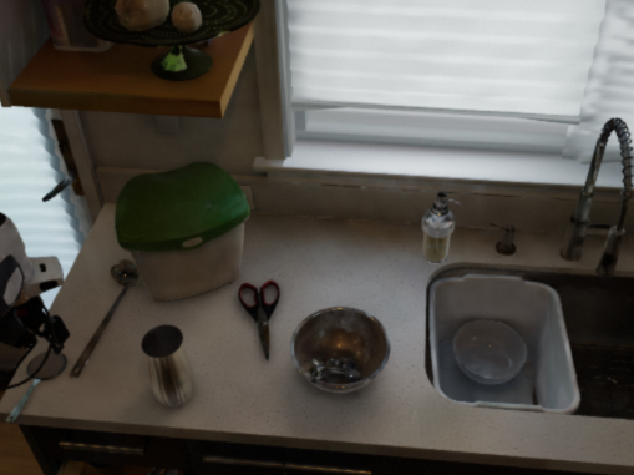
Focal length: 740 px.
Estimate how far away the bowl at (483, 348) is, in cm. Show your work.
Actual size ≈ 17.0 cm
Edges: (453, 351), (526, 351)
Apparent size = 526 - 453 = 73 px
Depth = focal length * actual size / apparent size = 740 * 17.0 / 73 = 172.3 cm
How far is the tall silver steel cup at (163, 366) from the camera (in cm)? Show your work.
Actual size ≈ 7.7 cm
Edges: (148, 371), (189, 358)
Apparent size = sqrt((189 - 148)^2 + (371 - 358)^2) = 43 px
Depth = focal length * actual size / apparent size = 740 * 7.7 / 43 = 132.5 cm
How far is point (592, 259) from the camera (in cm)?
175.3
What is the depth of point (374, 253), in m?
1.765
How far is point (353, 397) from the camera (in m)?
1.460
